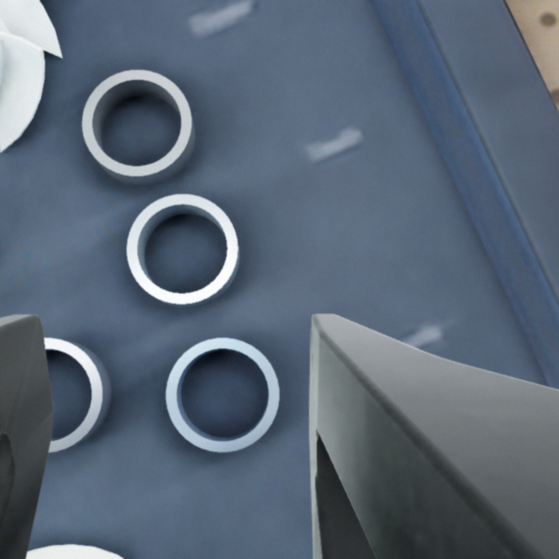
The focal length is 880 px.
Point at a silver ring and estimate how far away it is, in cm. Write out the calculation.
Position in the image: (102, 98)
Edges: (113, 75), (166, 181)
Span in pixels = sqrt((166 - 113)^2 + (181 - 75)^2) = 119 px
Physical span: about 2.5 cm
Depth = focal length * physical span / span in pixels = 880 * 2.5 / 119 = 18.5 cm
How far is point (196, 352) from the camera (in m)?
0.182
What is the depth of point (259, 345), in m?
0.195
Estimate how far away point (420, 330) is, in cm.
19.6
